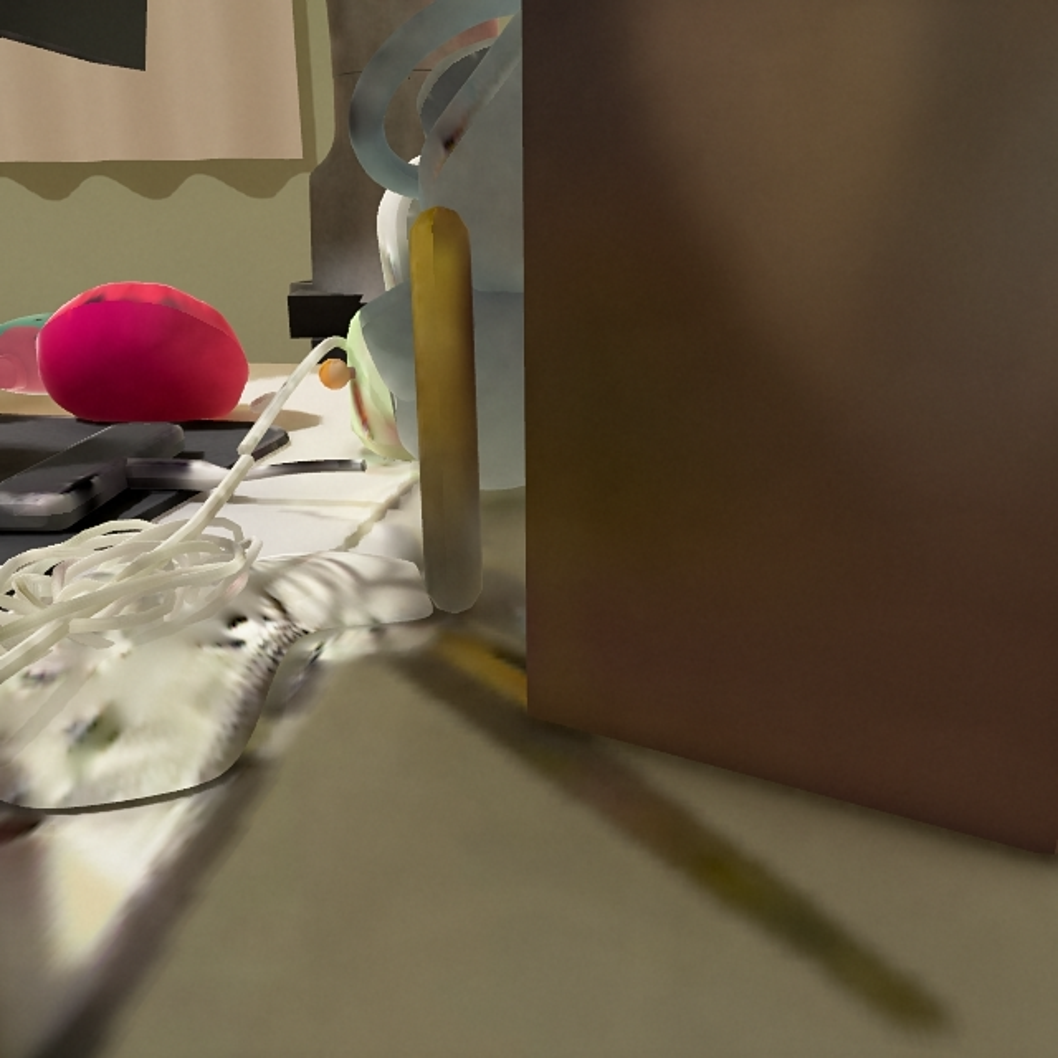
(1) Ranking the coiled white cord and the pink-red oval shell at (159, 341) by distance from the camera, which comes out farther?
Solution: pink-red oval shell
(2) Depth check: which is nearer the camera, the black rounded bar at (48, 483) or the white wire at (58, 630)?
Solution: white wire
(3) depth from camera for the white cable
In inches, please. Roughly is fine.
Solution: 12
